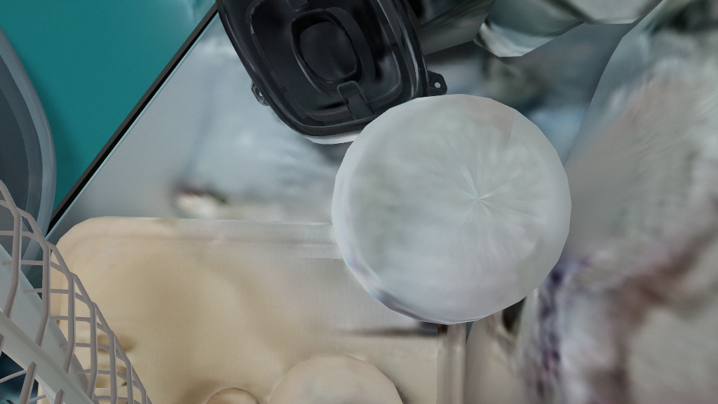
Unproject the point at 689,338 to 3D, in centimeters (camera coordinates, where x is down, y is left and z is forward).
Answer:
(5.4, -13.1, 18.5)

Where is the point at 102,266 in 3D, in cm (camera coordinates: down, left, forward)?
(3.9, 15.6, 28.4)

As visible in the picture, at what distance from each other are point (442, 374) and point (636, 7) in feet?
0.720

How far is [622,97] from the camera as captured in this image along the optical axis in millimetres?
323

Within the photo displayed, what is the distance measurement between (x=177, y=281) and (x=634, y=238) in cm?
25.1

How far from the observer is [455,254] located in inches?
6.82

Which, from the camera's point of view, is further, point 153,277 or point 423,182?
point 153,277

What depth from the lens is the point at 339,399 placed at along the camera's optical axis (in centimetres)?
20.9

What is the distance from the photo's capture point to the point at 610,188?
0.853 ft

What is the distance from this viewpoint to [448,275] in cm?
17.5

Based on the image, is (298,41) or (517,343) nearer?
(517,343)

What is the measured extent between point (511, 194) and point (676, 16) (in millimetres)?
232

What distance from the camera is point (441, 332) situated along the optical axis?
27.6 cm

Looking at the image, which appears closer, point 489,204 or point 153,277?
point 489,204

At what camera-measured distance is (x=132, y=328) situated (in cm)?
28.0

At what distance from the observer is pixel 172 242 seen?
0.287 m

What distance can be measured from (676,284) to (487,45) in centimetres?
21.7
